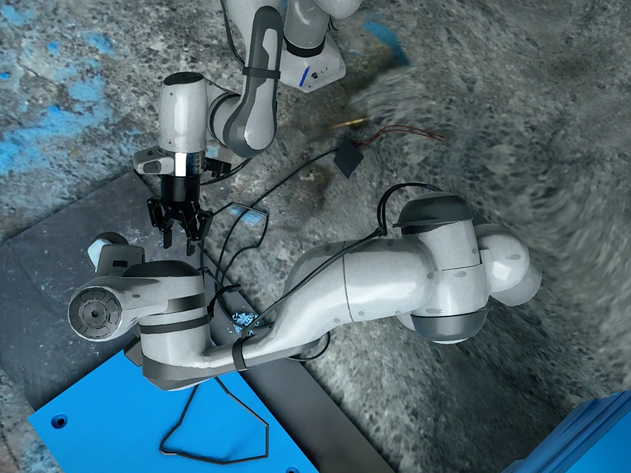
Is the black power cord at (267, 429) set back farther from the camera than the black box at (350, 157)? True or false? False
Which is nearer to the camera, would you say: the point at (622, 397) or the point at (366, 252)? The point at (366, 252)
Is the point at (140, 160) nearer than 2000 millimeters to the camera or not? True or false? True
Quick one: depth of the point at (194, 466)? 1114 millimeters
